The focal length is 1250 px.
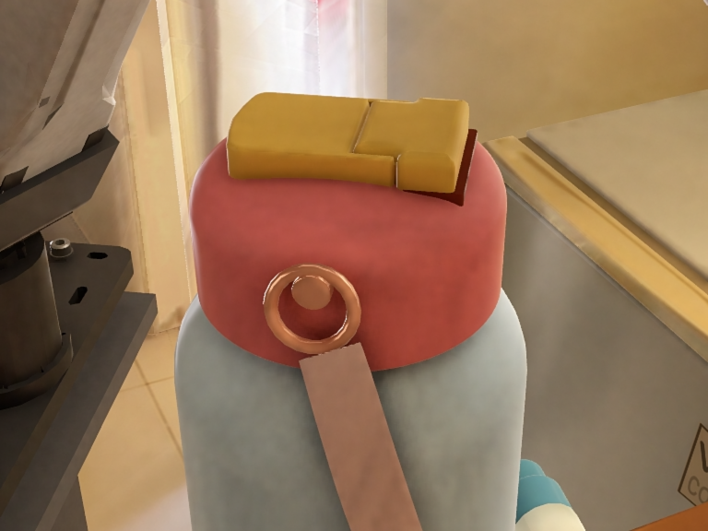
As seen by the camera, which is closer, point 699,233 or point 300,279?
point 300,279

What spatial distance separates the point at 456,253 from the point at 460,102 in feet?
0.126

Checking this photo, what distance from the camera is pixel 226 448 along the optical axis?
27.4 centimetres

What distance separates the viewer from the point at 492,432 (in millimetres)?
278

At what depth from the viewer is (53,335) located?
53.5cm

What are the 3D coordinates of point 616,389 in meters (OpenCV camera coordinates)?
(0.228, 0.108, 1.084)

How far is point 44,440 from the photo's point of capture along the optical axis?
55.4cm

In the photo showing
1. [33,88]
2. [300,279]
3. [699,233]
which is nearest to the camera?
[300,279]

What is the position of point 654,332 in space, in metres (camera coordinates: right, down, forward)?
(0.243, 0.054, 1.005)

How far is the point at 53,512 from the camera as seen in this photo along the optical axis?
52.7 centimetres

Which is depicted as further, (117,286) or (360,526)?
(117,286)

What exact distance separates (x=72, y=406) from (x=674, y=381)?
0.573 meters

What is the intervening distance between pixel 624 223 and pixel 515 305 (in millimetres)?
174

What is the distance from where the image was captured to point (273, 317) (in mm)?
249

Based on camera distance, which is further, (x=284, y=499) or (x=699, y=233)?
(x=699, y=233)

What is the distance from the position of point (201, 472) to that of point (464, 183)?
0.093m

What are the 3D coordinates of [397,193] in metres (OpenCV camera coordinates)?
(0.009, -0.015, 0.256)

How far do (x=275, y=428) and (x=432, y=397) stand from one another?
0.112ft

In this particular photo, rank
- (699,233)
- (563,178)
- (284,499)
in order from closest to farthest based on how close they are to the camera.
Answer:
1. (284,499)
2. (699,233)
3. (563,178)

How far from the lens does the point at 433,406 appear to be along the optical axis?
0.873 feet

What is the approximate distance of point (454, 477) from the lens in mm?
275

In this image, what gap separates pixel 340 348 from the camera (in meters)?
0.248

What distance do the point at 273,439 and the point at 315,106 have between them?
0.240 feet
